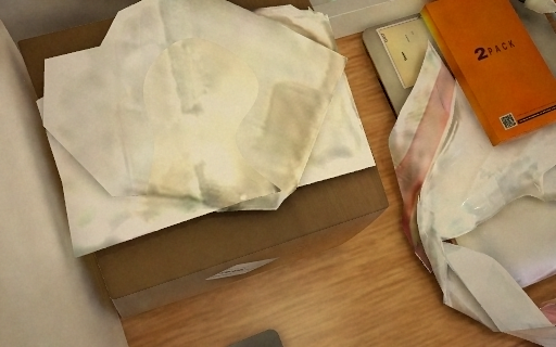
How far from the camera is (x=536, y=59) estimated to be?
26.11 inches

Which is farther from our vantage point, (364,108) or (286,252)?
(364,108)

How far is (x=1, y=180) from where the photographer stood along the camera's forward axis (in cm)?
27.3

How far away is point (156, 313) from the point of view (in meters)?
0.574

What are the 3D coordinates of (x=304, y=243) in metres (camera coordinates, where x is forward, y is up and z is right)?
(0.475, -0.054, 0.020)

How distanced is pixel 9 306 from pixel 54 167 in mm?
280

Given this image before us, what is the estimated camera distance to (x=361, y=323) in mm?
594

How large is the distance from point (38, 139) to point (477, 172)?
0.413m

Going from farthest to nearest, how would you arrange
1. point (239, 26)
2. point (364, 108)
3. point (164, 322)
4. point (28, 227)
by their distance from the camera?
point (364, 108)
point (164, 322)
point (239, 26)
point (28, 227)

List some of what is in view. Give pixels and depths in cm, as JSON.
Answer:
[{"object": "orange rectangular case", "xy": [490, 33], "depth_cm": 66.6}, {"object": "white paper", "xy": [197, 121], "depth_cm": 43.3}, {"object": "crumpled envelope", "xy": [108, 130], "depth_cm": 41.0}]

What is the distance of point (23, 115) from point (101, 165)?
6.4 centimetres

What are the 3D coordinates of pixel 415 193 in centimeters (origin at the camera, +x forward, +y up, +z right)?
(60.8, -2.0, 13.5)

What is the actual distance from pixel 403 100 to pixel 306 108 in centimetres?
22.9

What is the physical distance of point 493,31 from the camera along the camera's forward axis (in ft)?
2.188

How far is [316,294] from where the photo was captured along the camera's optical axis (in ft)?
1.959

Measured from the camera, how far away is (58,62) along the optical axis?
416mm

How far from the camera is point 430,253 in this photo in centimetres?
60.0

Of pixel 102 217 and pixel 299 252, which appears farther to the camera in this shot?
pixel 299 252
